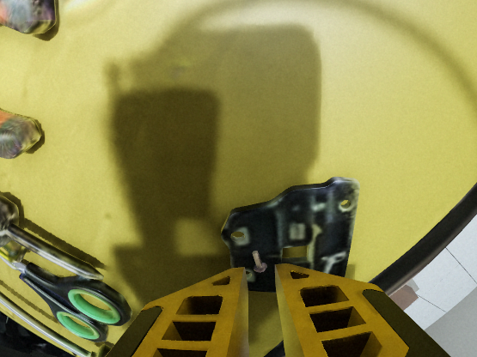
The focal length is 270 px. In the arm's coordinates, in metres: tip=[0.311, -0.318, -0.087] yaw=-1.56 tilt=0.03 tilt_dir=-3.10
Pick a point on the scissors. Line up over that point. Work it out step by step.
Scissors: pixel (67, 294)
Spot straight below the gripper: (260, 266)
Gap right in the picture ~ -0.102 m
Gap up in the picture ~ -0.021 m
Picture right, in the arm's axes = (cos(yaw), sin(yaw)) = (cos(-1.56), sin(-1.56)) = (0.011, -1.000)
Picture up, in the arm's axes = (-sin(yaw), cos(yaw)) = (1.000, 0.011)
Move = gap right * picture right + gap up * picture up = -0.102 * (0.011, -1.000) + (-0.021) * (1.000, 0.011) = (-0.022, 0.102) m
New position = tip + move = (0.311, -0.318) + (-0.022, 0.102) = (0.289, -0.216) m
Distance to move = sqrt((-0.022)**2 + 0.102**2) = 0.104 m
Already lined up (within 0.02 m)? 0.104 >= 0.02, so no
